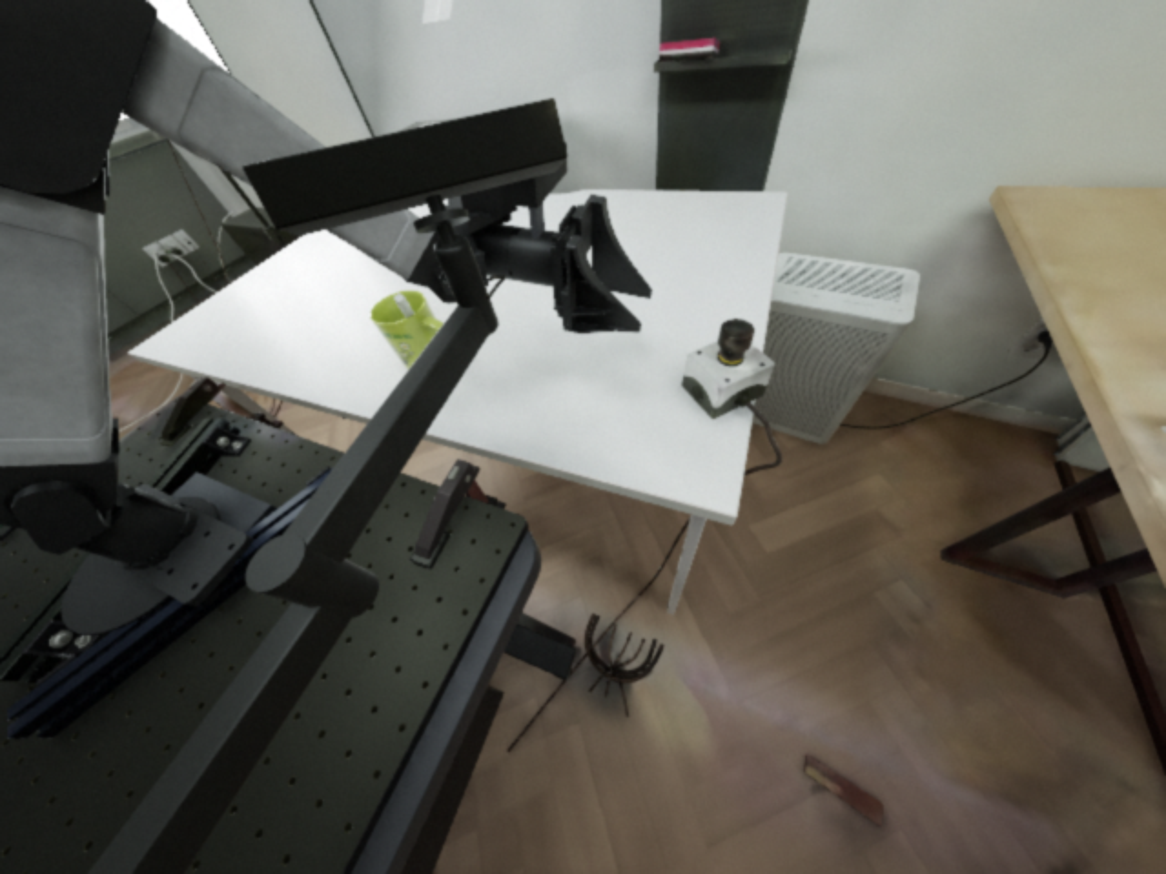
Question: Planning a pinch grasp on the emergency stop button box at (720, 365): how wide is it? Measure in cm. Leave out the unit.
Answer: 9.7

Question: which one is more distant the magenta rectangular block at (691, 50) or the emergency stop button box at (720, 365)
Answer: magenta rectangular block

